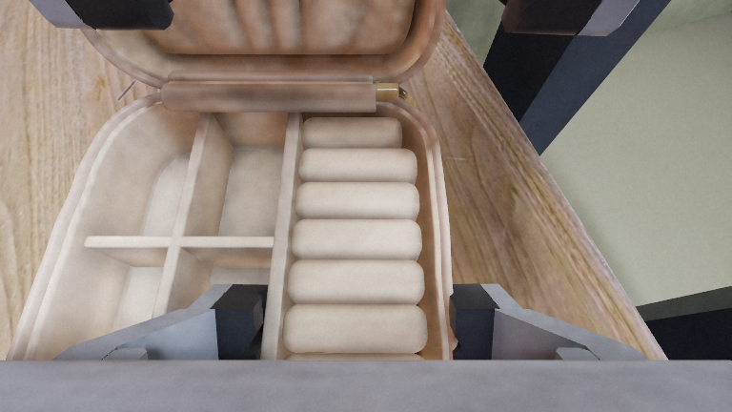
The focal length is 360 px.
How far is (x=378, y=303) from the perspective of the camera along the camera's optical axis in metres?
0.091

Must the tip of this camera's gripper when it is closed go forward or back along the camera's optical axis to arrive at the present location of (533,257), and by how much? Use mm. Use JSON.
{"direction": "forward", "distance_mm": 131}

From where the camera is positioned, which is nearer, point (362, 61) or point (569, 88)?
point (362, 61)

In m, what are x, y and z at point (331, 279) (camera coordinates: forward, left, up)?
(0.090, 0.009, -0.019)

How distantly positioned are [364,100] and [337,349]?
0.226 feet

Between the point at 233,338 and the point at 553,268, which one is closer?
the point at 233,338

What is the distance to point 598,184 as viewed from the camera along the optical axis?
1235 millimetres

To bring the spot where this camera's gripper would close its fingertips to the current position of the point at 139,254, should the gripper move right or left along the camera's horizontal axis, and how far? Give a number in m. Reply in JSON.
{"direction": "left", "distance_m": 0.061}

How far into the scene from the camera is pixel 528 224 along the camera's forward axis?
0.777ft

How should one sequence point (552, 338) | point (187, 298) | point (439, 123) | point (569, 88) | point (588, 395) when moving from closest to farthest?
point (588, 395) → point (552, 338) → point (187, 298) → point (439, 123) → point (569, 88)

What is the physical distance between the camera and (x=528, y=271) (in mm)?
224

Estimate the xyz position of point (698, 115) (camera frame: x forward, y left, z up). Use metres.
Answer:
(1.358, -1.267, 0.343)

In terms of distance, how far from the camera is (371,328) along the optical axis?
85 mm

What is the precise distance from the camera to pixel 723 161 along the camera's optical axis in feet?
4.185

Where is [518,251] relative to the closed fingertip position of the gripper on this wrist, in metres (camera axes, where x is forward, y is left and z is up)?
(0.132, -0.100, -0.001)

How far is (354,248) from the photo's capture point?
0.307 feet

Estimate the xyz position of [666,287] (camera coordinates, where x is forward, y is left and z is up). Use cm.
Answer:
(109.1, -92.1, -25.0)

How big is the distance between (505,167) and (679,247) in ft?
4.195

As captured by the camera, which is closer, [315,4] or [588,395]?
[588,395]

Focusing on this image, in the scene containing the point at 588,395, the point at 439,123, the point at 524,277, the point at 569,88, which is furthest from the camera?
the point at 569,88

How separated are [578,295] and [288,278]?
199mm

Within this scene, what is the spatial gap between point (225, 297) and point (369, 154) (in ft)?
0.177

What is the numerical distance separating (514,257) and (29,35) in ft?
1.411

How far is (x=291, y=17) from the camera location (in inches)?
4.09

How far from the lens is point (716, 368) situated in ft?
0.139

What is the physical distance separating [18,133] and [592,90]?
762 millimetres

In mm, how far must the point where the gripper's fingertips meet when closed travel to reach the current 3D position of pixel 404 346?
18
